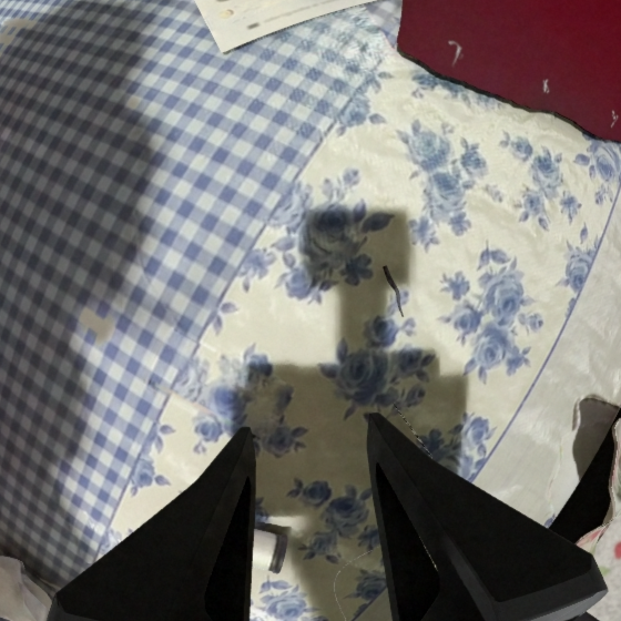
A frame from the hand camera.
What side-to-side motion aligns the claw with the dark red cloth at (459, 9)? Answer: right by 8.4 cm
How far are the pincers' tips from the point at (580, 486)? Answer: approx. 25.4 cm
how much further does the gripper need to advance to be level with the dark red cloth at (459, 9) Answer: approx. 12.1 cm
